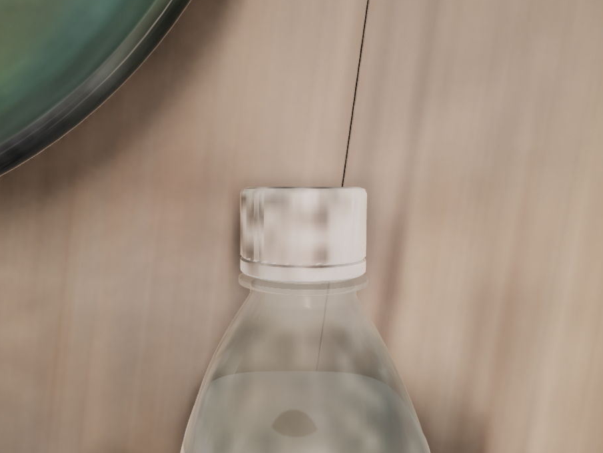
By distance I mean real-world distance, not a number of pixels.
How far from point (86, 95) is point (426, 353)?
4.57 inches

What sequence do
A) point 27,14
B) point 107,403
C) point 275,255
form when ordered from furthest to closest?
point 107,403 > point 27,14 > point 275,255

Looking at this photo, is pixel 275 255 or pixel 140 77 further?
pixel 140 77

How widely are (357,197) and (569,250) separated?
0.082m

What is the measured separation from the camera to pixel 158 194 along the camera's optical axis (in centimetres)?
13.4

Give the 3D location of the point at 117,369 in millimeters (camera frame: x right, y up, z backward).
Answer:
(-56, -43, -138)

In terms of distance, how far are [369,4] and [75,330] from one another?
128 millimetres

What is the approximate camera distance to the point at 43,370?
0.447 feet

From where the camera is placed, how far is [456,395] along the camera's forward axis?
0.146 meters

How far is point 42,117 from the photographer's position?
84 millimetres

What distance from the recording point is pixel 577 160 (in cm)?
14.2

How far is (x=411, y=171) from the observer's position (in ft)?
0.457

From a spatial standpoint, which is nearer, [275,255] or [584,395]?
[275,255]

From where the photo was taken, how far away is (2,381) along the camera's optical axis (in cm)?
13.6

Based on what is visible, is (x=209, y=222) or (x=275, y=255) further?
(x=209, y=222)

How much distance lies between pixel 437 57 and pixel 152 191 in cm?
9.1

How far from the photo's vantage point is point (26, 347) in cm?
13.5

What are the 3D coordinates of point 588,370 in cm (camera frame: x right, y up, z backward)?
(8.6, -4.3, -14.8)

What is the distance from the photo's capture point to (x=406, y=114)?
0.138m

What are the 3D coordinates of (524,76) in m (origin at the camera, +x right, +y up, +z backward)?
(0.064, 0.043, -0.139)

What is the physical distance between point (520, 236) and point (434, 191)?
29mm

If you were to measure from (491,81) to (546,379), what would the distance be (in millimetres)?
91

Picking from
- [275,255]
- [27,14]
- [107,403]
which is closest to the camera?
[275,255]
